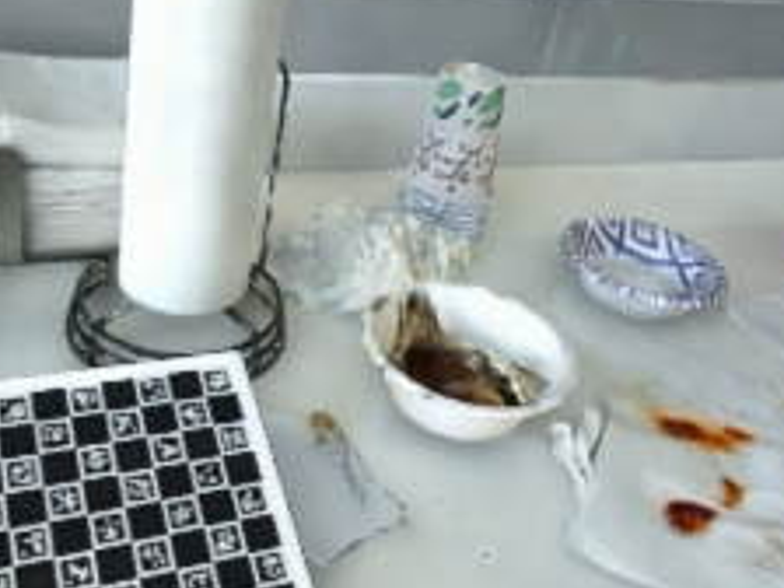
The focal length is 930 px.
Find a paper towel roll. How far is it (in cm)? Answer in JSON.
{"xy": [208, 22], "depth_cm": 56.1}
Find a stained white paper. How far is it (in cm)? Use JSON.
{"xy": [736, 488], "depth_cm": 65.8}
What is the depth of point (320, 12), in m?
0.931
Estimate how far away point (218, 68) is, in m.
0.577
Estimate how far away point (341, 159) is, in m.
1.007
